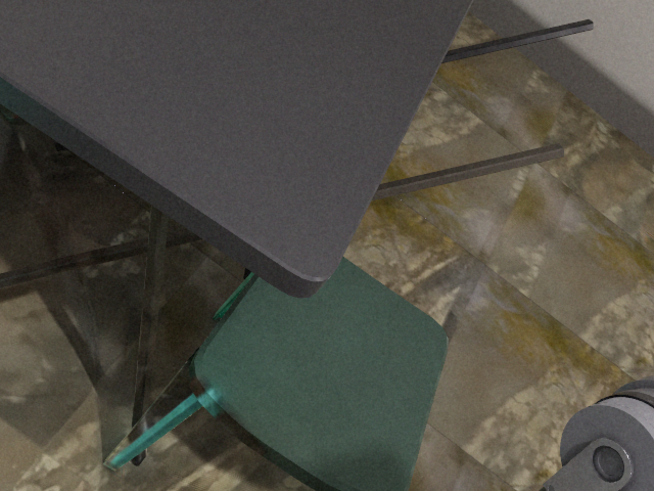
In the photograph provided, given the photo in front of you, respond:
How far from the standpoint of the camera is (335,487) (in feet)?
4.372

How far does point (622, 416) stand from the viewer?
68.3cm

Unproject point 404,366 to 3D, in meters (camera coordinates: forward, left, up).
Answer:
(1.538, -0.136, -0.215)

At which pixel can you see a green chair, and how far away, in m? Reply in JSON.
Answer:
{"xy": [315, 403], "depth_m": 1.401}

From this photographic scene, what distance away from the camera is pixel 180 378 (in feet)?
4.430

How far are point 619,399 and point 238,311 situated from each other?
0.818m

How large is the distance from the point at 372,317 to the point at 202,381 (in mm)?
373

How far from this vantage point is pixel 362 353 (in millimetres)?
1514

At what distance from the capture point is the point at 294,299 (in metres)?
1.508

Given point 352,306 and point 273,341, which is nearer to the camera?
point 273,341

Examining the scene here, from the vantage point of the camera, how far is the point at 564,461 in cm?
72.8

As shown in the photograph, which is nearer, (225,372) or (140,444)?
(225,372)

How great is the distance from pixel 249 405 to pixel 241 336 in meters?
0.123

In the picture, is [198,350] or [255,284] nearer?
[198,350]

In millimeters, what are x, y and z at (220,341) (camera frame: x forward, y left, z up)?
(1378, 169, -152)

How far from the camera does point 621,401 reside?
2.305ft

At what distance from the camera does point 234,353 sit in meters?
1.378

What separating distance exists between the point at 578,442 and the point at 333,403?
0.737 metres
